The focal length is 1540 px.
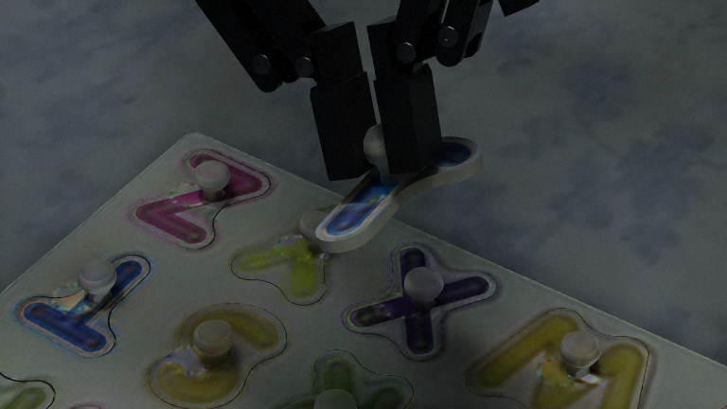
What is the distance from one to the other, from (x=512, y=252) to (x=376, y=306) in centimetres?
5.6

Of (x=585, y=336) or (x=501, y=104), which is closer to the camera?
(x=585, y=336)

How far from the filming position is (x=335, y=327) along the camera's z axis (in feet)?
1.59

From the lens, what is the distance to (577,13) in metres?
0.62

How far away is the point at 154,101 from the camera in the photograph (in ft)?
1.90

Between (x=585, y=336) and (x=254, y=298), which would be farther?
(x=254, y=298)

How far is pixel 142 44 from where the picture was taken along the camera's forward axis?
1.991 ft

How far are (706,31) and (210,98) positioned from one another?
198 millimetres

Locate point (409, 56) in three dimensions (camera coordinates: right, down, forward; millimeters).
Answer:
(10, -32, 330)

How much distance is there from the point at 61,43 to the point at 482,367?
0.24 meters

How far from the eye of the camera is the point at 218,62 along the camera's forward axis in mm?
597

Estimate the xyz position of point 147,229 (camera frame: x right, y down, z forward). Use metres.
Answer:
(-0.073, 0.008, 0.520)

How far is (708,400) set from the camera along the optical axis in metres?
0.46

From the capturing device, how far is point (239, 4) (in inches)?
13.98

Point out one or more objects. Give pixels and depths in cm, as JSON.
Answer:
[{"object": "alphabet peg puzzle board", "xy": [184, 293], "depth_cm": 49.7}]

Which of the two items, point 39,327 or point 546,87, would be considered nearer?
point 39,327

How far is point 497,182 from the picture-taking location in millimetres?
545

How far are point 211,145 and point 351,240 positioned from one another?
226 mm
